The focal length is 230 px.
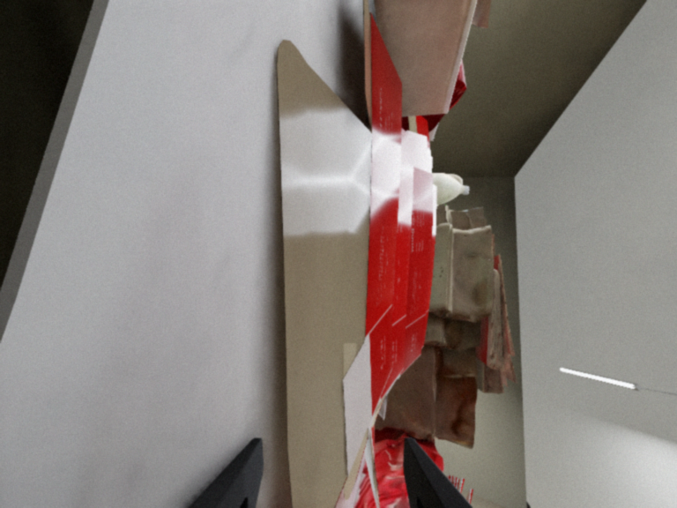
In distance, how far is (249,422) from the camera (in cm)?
8.2

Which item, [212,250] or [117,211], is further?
[212,250]

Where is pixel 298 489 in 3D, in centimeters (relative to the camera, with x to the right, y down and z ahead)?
(-1.7, 10.2, 10.1)

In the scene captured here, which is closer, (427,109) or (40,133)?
(427,109)

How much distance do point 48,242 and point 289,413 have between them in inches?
3.60

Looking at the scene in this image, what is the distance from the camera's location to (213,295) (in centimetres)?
6.2

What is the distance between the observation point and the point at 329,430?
0.134 meters

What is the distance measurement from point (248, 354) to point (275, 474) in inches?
2.79

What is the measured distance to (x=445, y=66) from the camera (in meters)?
0.255

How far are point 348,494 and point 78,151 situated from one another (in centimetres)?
22.8

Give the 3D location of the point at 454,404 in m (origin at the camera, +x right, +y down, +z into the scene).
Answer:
(0.308, 0.400, 0.623)

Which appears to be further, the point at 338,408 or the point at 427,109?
the point at 427,109

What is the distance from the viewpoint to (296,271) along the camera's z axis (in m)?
0.094

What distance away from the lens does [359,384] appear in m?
0.175

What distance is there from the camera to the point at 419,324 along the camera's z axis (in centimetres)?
39.1

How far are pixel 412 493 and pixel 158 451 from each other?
0.076 metres

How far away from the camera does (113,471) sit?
0.141ft

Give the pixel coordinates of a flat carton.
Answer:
(343, 168)
